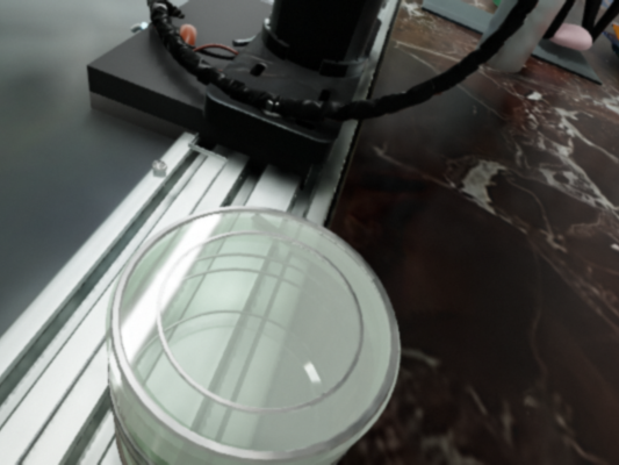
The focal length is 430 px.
closer one? pixel x=168, y=107 / pixel x=512, y=417
=> Pixel x=512, y=417.
Taking depth into account, what's the distance between pixel x=408, y=342 and pixel x=461, y=416?
=> 1.3 in.
Guess how far pixel x=458, y=72 is from the lens.
=> 8.0 in.
How far off is pixel x=168, y=107 from pixel x=424, y=150?
=> 6.5 in.
Length of the straight line joining pixel x=512, y=417 and pixel x=458, y=72?
=> 6.0 in.
Does pixel x=424, y=150 lie beyond 20 in of the camera? Return a boolean.
=> False
